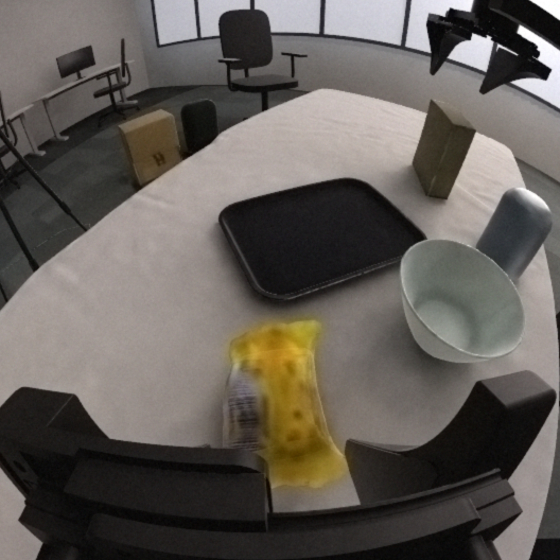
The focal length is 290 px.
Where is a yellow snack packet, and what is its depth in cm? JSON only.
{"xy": [274, 381], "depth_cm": 18.0}
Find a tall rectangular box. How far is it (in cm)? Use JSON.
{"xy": [447, 162], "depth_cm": 31.9}
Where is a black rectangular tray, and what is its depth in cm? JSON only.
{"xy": [287, 230], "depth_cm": 31.2}
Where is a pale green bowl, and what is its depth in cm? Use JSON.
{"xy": [453, 303], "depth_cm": 25.0}
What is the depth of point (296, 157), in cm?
42.6
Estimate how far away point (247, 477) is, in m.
0.034
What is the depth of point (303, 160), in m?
0.420
